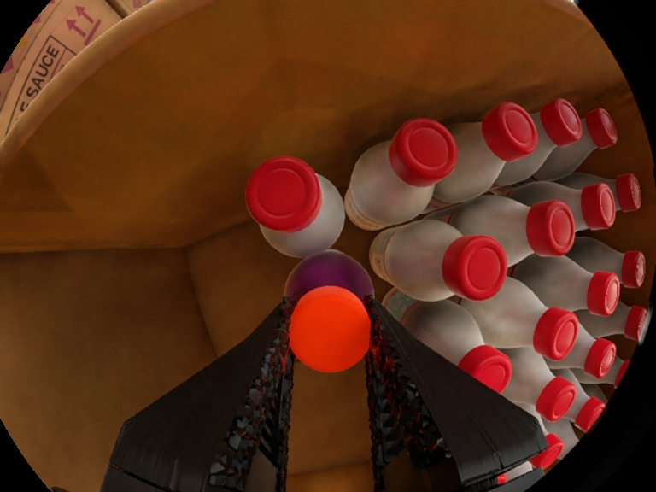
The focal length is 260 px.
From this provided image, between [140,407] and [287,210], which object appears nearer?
[287,210]

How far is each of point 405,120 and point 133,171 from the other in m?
0.14

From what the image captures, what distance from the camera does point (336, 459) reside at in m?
0.26

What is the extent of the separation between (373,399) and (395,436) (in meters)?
0.01

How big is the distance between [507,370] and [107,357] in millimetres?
237

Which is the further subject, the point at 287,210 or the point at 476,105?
the point at 476,105

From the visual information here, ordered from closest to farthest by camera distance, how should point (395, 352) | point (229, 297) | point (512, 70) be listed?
point (395, 352) → point (512, 70) → point (229, 297)

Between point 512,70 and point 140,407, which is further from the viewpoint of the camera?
point 140,407

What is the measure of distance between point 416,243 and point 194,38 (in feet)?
0.44

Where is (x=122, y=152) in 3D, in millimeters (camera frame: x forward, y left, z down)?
(63, 70, -32)

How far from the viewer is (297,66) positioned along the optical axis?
63mm

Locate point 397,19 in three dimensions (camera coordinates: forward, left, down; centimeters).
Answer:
(5.0, -2.0, -6.4)

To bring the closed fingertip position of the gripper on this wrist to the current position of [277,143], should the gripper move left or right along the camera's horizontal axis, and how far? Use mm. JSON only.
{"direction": "left", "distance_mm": 25}

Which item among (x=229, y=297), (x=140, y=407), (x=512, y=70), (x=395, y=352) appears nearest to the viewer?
(x=395, y=352)

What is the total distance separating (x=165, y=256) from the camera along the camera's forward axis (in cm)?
21.8

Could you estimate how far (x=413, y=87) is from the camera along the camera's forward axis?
94 mm

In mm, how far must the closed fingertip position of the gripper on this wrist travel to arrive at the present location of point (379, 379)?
34

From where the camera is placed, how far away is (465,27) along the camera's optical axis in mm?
54

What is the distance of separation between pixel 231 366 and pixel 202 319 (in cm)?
24.5

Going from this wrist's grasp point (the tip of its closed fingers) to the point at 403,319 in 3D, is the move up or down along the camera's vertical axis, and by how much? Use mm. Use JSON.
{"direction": "down", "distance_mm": 29}

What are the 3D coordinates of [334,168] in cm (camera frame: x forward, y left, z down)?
(18.6, -0.5, -5.8)

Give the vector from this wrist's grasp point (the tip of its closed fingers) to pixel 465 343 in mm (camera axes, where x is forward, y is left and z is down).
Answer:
(18, -74, 28)

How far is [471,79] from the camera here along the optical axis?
0.303 ft

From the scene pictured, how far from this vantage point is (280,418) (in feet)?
0.22

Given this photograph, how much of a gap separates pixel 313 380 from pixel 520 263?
240 millimetres

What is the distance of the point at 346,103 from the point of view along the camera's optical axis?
0.314 ft

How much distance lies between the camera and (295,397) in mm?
258
